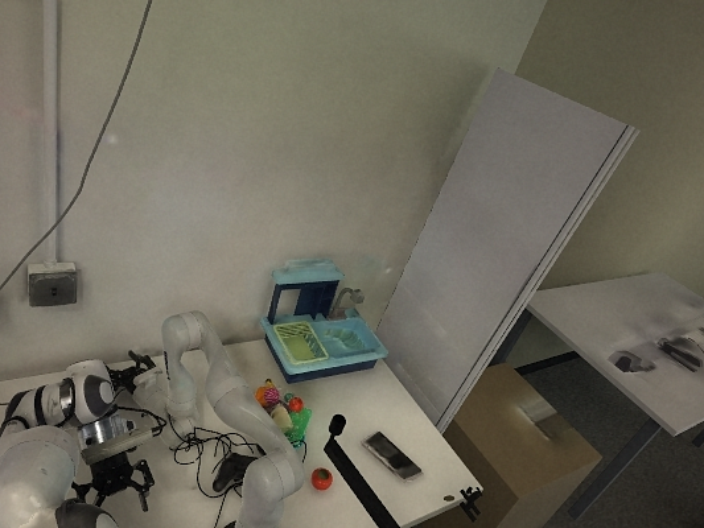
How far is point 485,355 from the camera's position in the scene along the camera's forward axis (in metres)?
1.657

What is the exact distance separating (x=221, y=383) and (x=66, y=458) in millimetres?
382

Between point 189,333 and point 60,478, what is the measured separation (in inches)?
19.63

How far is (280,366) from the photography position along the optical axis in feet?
5.572

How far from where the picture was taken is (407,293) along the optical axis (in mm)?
1935

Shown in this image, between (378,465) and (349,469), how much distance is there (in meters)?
0.731

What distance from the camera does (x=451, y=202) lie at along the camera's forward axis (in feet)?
5.848

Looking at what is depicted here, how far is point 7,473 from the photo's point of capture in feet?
2.213

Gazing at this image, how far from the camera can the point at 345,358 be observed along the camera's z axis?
1694 millimetres

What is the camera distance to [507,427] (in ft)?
6.985

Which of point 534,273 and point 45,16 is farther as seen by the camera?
point 534,273

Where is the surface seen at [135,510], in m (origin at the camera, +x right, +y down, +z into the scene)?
(-0.514, 0.584, 1.182)

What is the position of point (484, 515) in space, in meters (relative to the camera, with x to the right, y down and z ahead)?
(0.507, 0.969, 1.974)

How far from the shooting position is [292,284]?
1662 mm

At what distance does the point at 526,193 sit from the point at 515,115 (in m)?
0.250

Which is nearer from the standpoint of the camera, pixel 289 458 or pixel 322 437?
pixel 289 458

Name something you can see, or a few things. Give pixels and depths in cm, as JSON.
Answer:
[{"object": "blue toy sink", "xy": [316, 284], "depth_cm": 171.5}, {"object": "black rectangular slab", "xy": [375, 441], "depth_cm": 155.0}, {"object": "toy sink dish rack", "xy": [301, 345], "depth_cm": 175.8}]

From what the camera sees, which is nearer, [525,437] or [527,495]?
[527,495]
